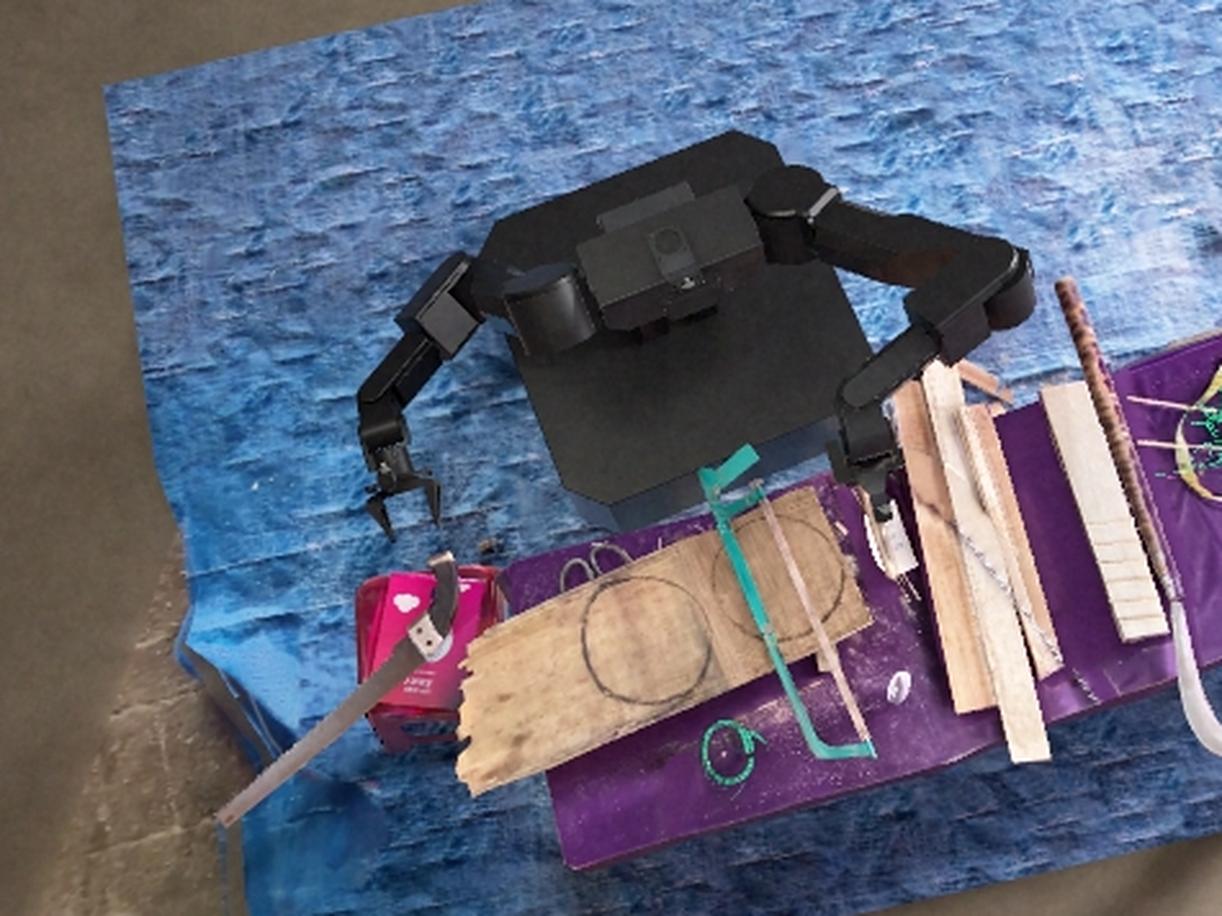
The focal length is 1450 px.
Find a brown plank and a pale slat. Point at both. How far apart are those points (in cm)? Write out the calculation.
Brown plank: pixel (1017, 544), depth ≈ 217.0 cm
Pale slat: pixel (1120, 539), depth ≈ 214.5 cm
Difference in the image plane ≈ 14.8 cm
Depth difference = 217.0 - 214.5 = 2.5 cm
Distance = √(difference in the image plane² + depth difference²) = √(14.8² + 2.5²) = 15.0 cm
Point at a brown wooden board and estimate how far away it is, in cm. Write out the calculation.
Pixel: (665, 639)
Edges: (460, 722), (746, 597)
Apparent span = √((746 - 460)² + (722 - 597)²) = 312 px
Real span ≈ 44.3 cm
Depth = focal length · real span / apparent span = 1450 · 44.3 / 312 = 205.9 cm
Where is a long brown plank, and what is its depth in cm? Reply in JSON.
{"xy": [960, 659], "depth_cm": 212.7}
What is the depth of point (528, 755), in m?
2.03
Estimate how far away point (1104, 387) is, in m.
2.21
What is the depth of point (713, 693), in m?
2.06
